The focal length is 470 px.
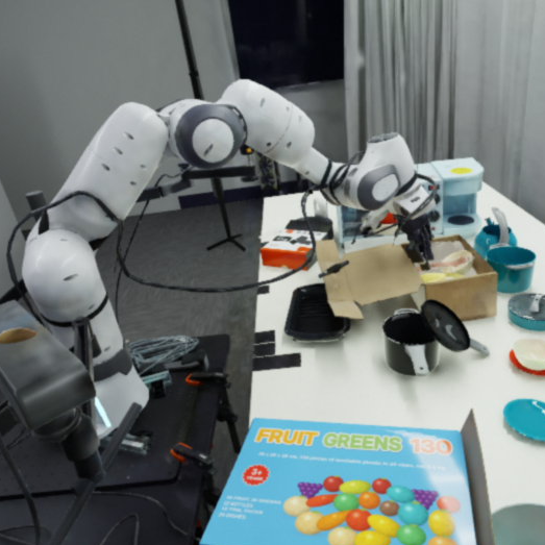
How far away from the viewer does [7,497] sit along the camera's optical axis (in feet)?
2.85

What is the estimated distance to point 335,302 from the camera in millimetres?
1024

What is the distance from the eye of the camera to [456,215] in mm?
1510

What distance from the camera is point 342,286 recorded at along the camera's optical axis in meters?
1.10

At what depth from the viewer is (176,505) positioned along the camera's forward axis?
0.80 m

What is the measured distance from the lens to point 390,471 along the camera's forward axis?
1.784 ft

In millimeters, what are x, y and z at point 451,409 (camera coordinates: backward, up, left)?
(-837, -246, -324)

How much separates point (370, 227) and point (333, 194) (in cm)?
12.2

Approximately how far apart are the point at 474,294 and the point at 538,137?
1.21m

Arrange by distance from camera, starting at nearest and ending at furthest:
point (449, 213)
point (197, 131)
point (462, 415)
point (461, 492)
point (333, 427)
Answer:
1. point (461, 492)
2. point (333, 427)
3. point (197, 131)
4. point (462, 415)
5. point (449, 213)

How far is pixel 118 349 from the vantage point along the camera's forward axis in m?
0.91

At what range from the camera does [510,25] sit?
2055mm

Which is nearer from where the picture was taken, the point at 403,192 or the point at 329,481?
the point at 329,481

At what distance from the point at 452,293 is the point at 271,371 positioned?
43.5 cm

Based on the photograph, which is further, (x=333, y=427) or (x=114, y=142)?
(x=114, y=142)

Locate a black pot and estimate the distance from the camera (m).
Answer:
(417, 355), 0.863 m

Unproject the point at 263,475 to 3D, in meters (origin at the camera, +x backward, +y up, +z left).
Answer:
(-0.567, -0.244, 0.011)

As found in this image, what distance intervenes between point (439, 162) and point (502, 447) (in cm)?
99.5
